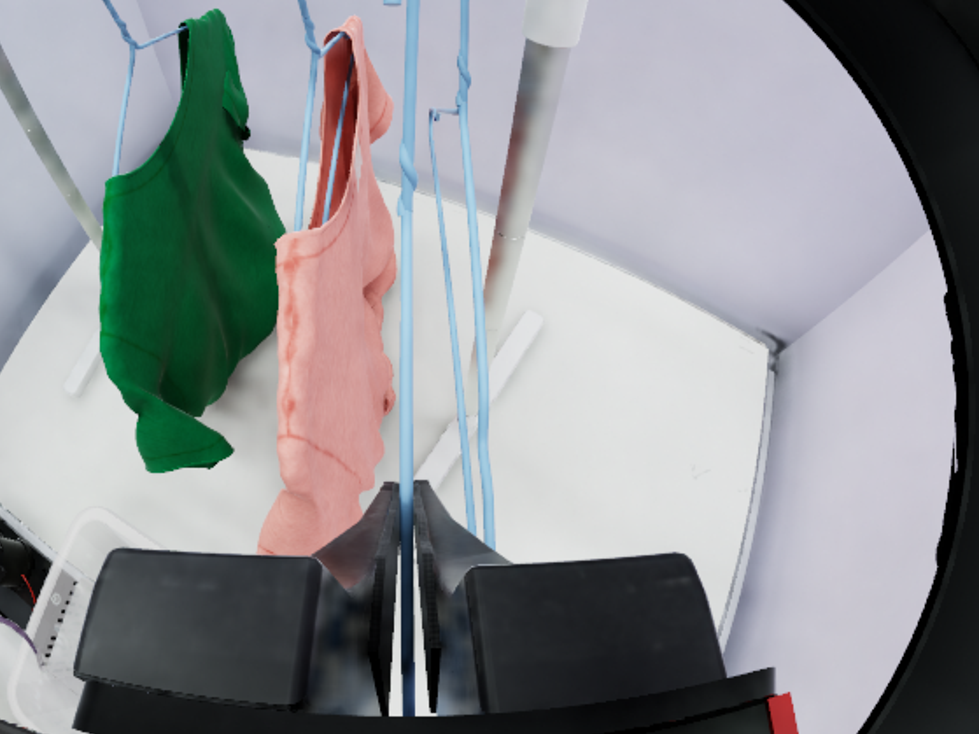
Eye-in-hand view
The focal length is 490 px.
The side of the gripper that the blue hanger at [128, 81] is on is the left.
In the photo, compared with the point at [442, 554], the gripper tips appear higher.
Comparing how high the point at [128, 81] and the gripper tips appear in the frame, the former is higher.
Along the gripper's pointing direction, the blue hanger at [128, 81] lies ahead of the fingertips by 23.4 centimeters.
